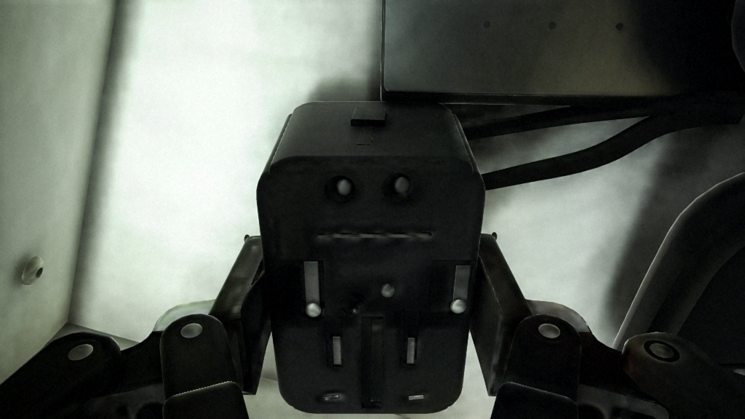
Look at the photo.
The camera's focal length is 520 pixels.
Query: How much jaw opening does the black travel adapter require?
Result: 48 mm.
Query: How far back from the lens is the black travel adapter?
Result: 121 mm.
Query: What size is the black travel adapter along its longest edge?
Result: 82 mm.
